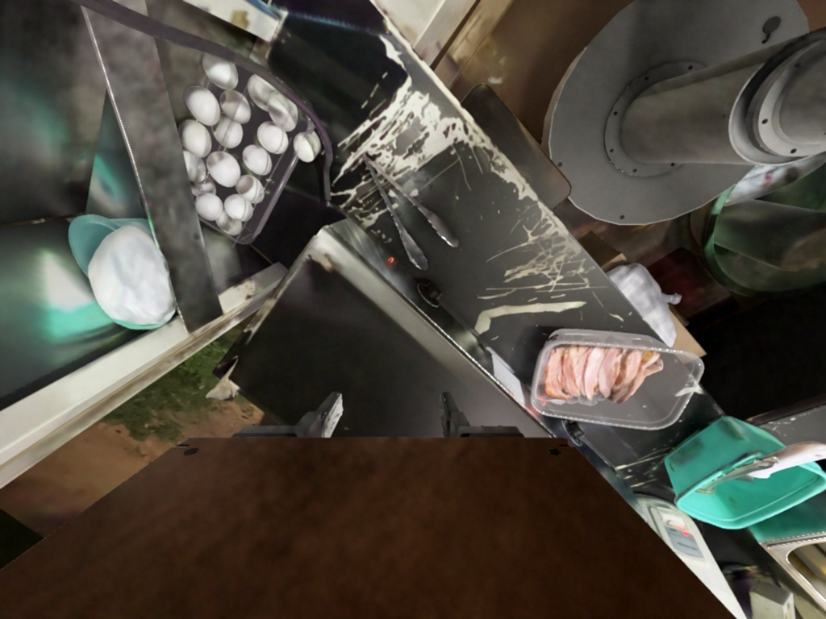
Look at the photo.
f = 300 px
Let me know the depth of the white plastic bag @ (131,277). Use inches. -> roughly 12.9 inches
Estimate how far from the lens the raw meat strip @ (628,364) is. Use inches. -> roughly 20.1 inches
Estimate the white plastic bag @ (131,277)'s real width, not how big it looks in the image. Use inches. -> roughly 3.6 inches
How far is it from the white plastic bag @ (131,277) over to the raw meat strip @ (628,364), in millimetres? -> roughly 719 millimetres
